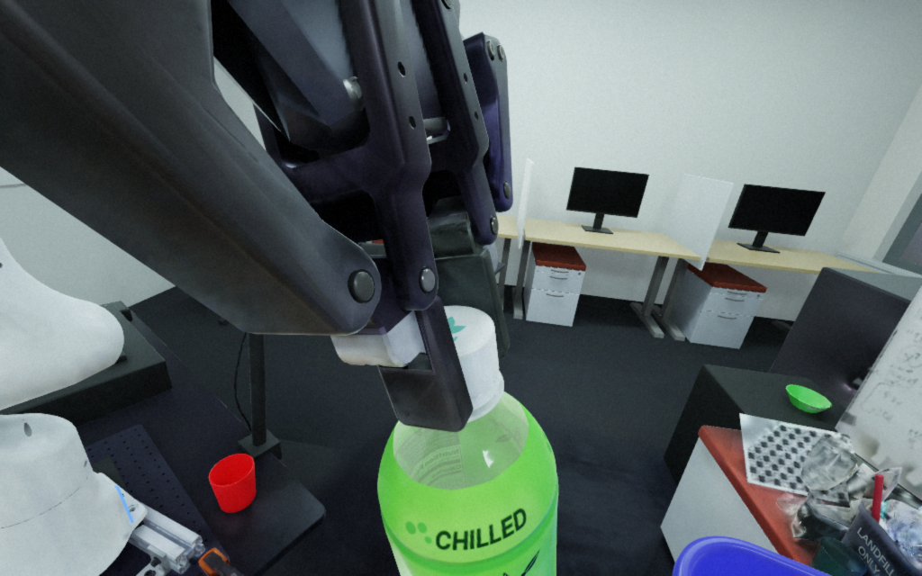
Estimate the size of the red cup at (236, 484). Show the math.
Physical size ≈ 10.0 cm
Edges: (225, 457), (246, 506)
Size in the image = √((246 − 225)² + (506 − 457)²) = 53 px
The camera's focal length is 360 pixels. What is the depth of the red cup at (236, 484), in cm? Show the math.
Distance = focal length × physical size / size in the image = 360 × 10.0 / 53 = 67.9 cm
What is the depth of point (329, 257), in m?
0.053
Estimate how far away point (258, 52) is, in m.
0.060
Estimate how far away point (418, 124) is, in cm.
6.9
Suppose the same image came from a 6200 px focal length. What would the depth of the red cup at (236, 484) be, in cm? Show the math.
Distance = focal length × physical size / size in the image = 6200 × 10.0 / 53 = 1169.8 cm
